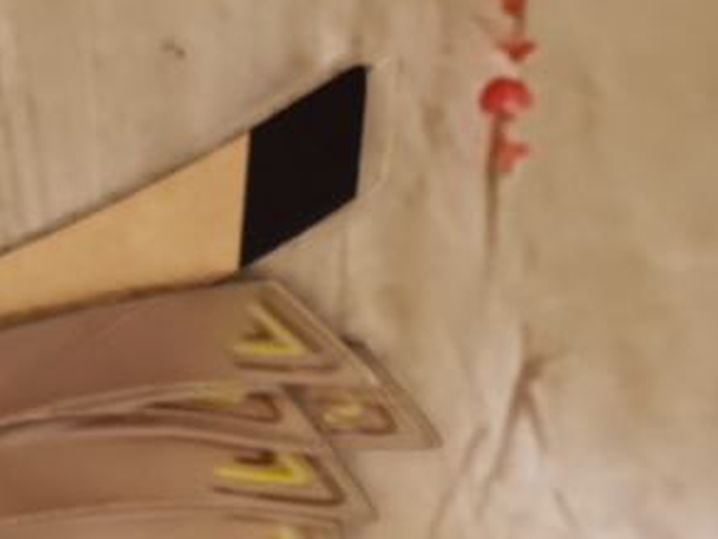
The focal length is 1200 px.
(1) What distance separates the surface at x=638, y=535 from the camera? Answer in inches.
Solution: Around 16.1 in.
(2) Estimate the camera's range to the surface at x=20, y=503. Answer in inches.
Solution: Its depth is about 14.8 in.
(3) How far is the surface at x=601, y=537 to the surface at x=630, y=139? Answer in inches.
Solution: Roughly 5.3 in.
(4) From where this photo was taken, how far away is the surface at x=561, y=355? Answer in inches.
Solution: Somewhere near 16.0 in.
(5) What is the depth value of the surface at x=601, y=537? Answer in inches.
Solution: Maybe 16.0 in.
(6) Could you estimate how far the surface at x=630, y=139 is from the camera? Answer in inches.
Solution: I'd estimate 16.2 in.
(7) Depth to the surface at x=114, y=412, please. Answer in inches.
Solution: 15.0 in from the camera.
